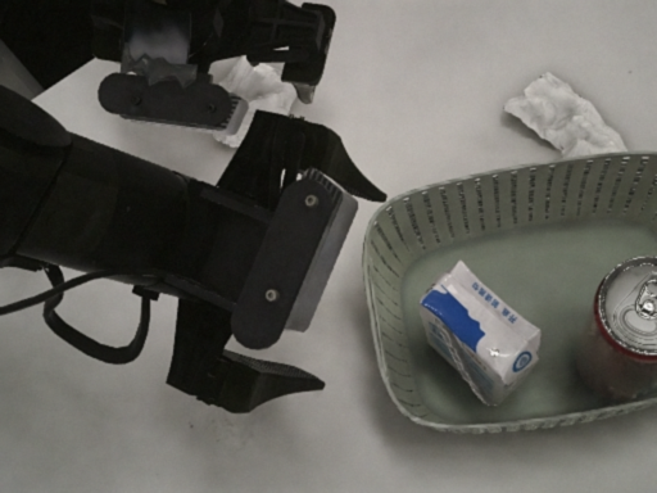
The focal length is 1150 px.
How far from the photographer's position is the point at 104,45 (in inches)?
28.64

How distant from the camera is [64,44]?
1.334m

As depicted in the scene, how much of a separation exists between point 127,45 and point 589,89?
0.338 m

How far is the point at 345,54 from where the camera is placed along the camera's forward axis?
2.751 ft

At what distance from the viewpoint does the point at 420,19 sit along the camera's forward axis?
83.9 cm

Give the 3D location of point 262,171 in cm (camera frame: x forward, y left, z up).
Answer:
(56.9, 3.3, 3.7)

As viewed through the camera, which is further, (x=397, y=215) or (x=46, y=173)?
(x=397, y=215)

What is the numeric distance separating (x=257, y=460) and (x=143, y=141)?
0.248 meters

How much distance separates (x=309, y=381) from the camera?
0.610 metres

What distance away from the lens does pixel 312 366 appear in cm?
77.4

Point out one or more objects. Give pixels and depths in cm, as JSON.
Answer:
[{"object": "white crumpled tissue", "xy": [578, 113], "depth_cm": 78.8}]

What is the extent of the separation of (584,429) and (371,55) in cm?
30.5

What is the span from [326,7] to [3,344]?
0.329m

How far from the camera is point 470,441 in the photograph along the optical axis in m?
0.747

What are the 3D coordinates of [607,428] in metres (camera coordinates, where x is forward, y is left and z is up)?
(0.738, -0.180, -0.117)

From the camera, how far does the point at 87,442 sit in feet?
2.555

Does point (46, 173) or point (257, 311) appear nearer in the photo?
point (46, 173)

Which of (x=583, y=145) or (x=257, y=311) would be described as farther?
(x=583, y=145)
